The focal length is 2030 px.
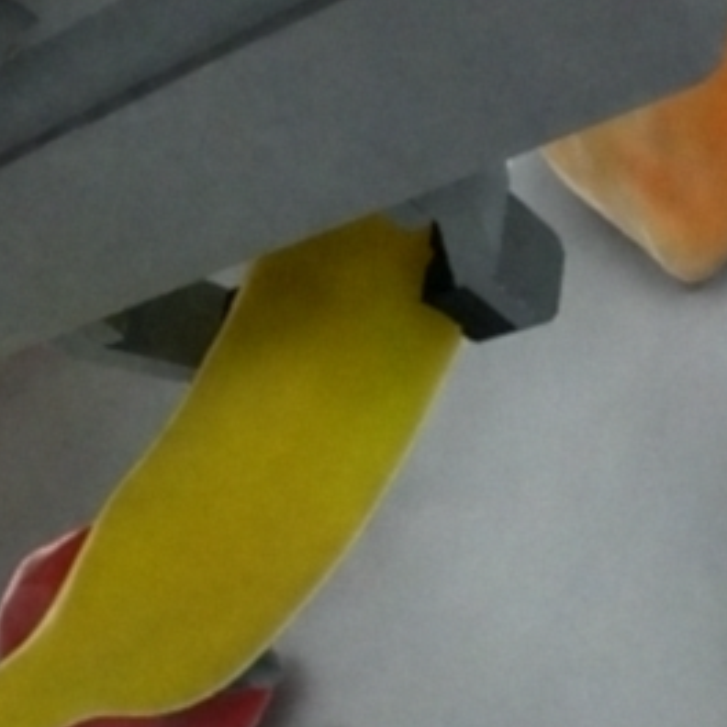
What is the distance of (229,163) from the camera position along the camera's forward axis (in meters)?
0.292

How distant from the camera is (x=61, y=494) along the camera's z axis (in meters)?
0.661

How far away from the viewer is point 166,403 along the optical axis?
65.4 cm

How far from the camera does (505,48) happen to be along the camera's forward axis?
0.263 m

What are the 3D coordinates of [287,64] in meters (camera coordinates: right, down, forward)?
(-0.010, -0.039, 0.272)

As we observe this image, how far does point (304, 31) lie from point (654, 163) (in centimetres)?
26.3

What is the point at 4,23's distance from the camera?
269 mm

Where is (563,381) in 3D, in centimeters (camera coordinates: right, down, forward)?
(5.1, 0.5, 53.3)

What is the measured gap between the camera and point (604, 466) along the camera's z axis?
1.649ft

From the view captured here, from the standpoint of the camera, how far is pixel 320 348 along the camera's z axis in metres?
0.324

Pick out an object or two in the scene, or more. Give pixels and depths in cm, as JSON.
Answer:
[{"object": "banana", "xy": [318, 406], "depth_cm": 32.1}]

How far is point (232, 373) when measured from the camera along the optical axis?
0.327 meters

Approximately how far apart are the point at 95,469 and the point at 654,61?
419mm
